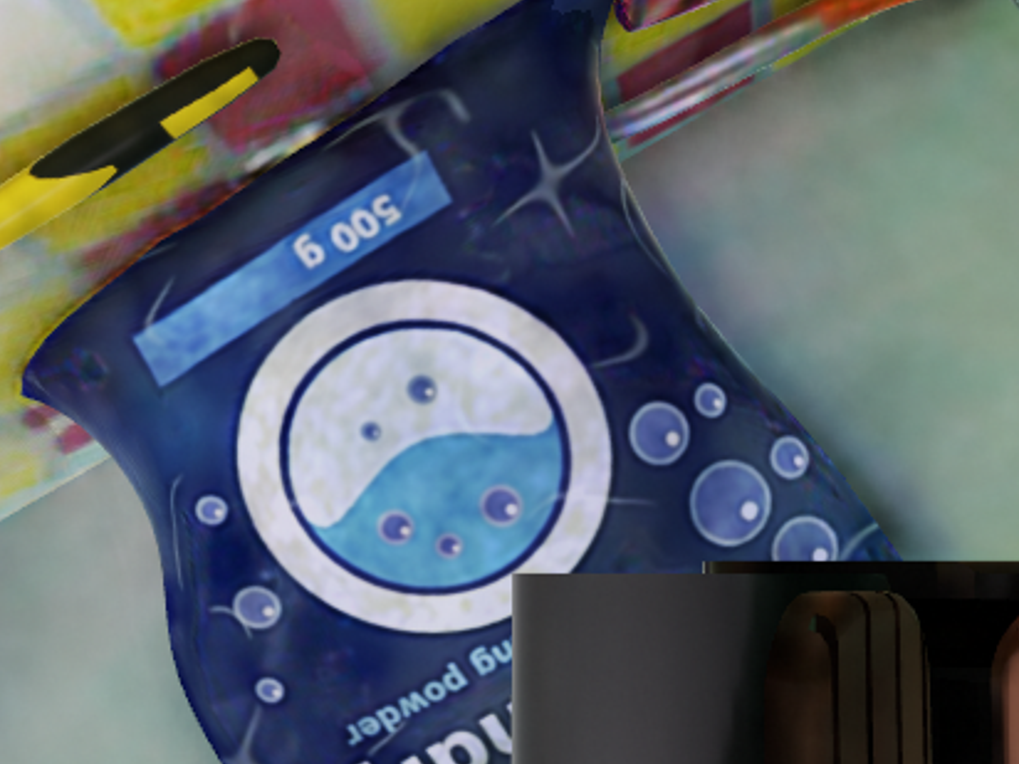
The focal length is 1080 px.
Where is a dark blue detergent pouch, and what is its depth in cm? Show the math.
Pixel: (372, 505)
Edges: (165, 615), (697, 305)
Apparent span = √((697 − 165)² + (615 − 305)²) = 616 px
Real span ≈ 15.7 cm
Depth = focal length × real span / apparent span = 1080 × 15.7 / 616 = 27.5 cm
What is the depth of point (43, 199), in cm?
23.0
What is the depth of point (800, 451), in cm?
26.2
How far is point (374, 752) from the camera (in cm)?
27.0
